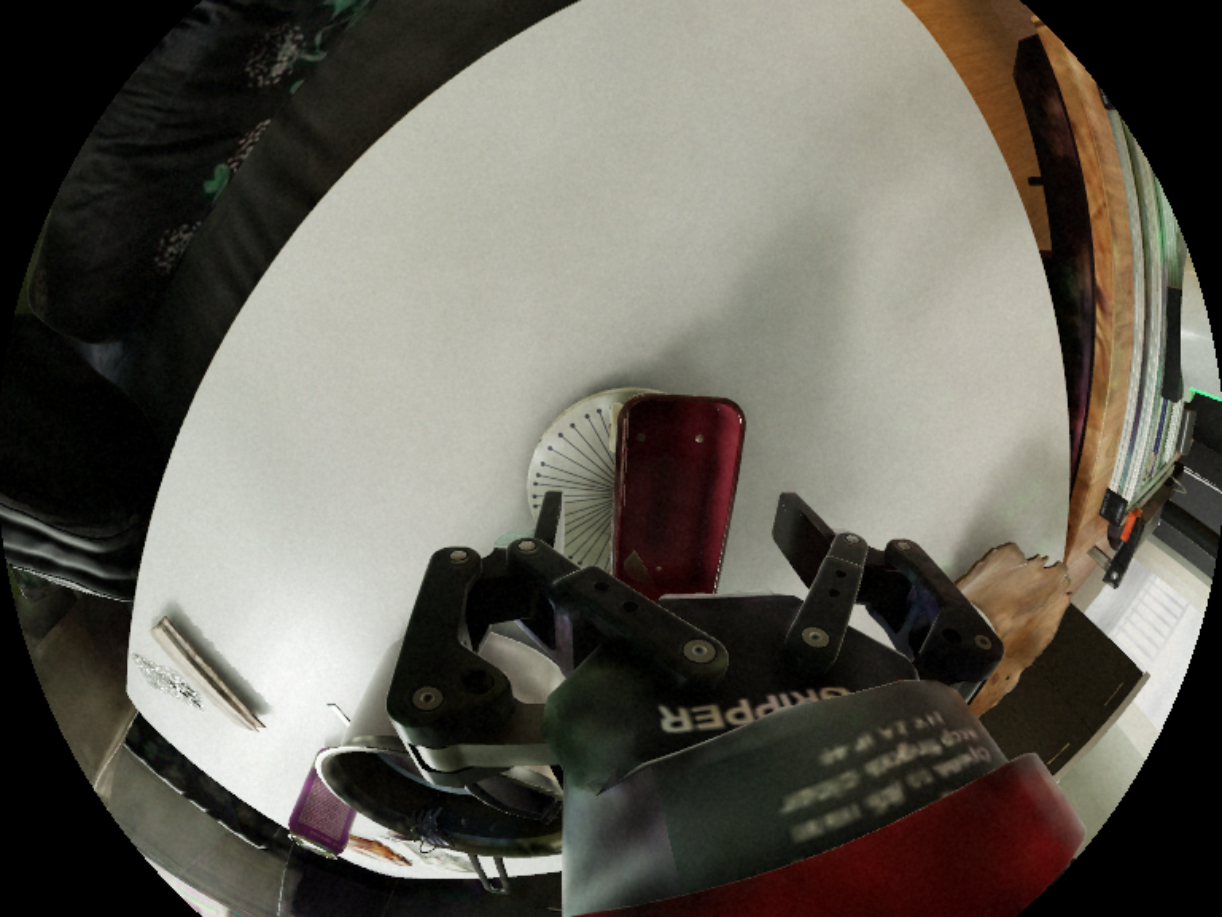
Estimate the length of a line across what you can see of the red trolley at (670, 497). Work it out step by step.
True span ≈ 4.9 cm
Opposite edges: (612, 496), (734, 499)
Span in the image = √((734 - 612)² + (499 - 496)²) = 122 px
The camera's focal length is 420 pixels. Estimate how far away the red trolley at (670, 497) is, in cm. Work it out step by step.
Distance = focal length · true span / span in the image = 420 · 4.9 / 122 = 16.9 cm
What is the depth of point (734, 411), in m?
0.152
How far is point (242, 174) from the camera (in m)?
0.282
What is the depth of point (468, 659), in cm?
7.3
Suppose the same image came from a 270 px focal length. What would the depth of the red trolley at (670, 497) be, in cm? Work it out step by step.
Distance = focal length · true span / span in the image = 270 · 4.9 / 122 = 10.8 cm
